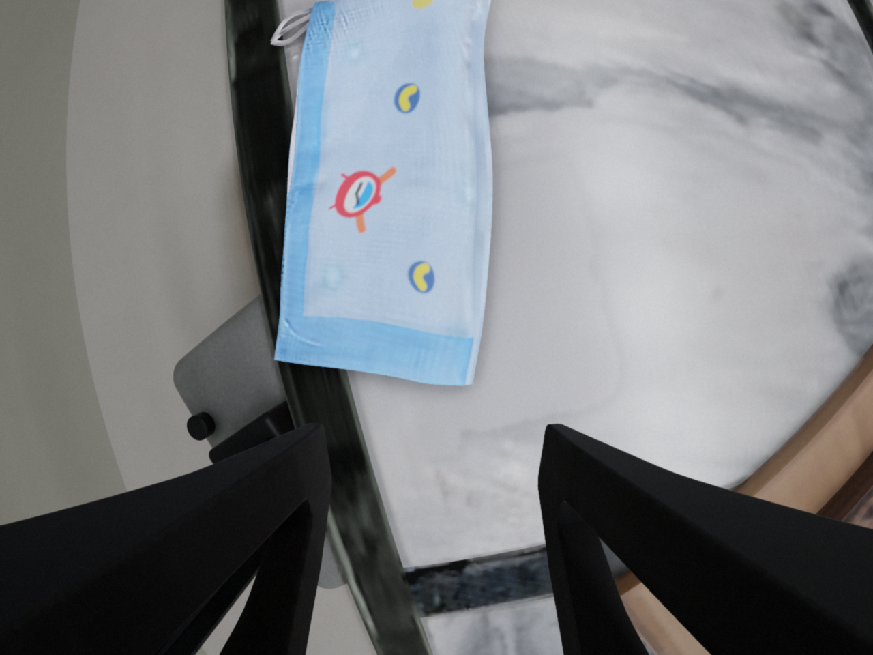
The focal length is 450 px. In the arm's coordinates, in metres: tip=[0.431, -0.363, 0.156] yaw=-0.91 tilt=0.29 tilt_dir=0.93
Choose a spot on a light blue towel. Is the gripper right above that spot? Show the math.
Light blue towel: at (360, 265)
Going straight down, the gripper lands at: (459, 342)
Error right in the image ≈ -0.059 m
Error up in the image ≈ 0.045 m
Image right, in the arm's axes = (cos(yaw), sin(yaw)) = (cos(-0.91), sin(-0.91)) = (0.614, -0.790)
Image up, in the arm's axes = (-sin(yaw), cos(yaw)) = (0.790, 0.614)
Move = error right * image right + error up * image up = -0.059 * (0.614, -0.790) + 0.045 * (0.790, 0.614) = (-0.001, 0.074) m
Target = tip + move = (0.431, -0.363) + (-0.001, 0.074) = (0.430, -0.289) m
Distance to move = sqrt((-0.001)^2 + 0.074^2) = 0.074 m
Lined up (within 0.02 m)? 0.074 >= 0.02, so no
